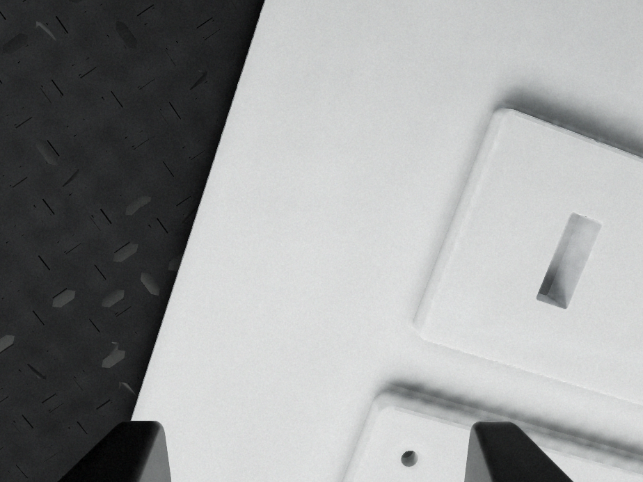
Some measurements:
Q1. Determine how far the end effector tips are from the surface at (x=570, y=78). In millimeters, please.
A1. My estimate: 112 mm.

